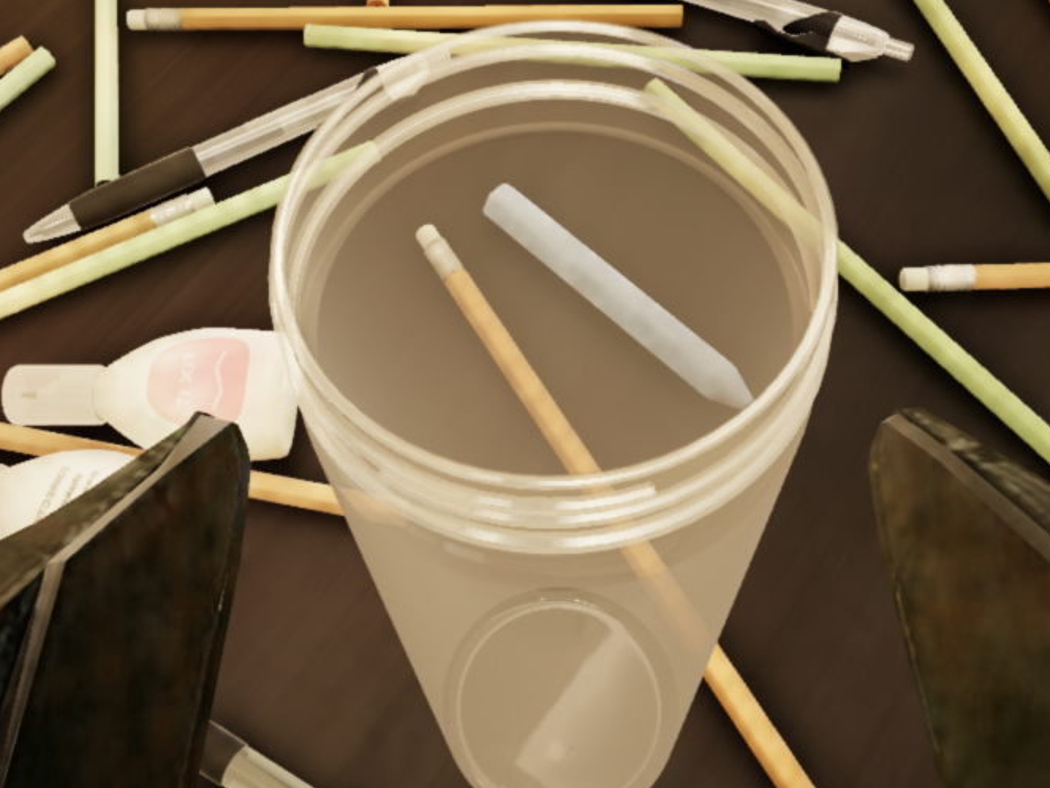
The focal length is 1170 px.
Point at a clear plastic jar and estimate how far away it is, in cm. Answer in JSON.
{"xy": [565, 405], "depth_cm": 20.5}
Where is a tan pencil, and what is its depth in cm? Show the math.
Position in the image: (478, 13)
Endpoints: (126, 20), (683, 15)
Size in the image = sqrt((683 - 126)^2 + (20 - 15)^2) = 557 px
Real size ≈ 18.6 cm
Depth = focal length * real size / size in the image = 1170 * 18.6 / 557 = 39.1 cm
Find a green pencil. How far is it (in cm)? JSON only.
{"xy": [925, 334], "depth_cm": 31.9}
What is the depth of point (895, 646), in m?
0.286
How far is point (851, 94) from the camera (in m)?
0.370
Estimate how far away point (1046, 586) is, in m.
0.099
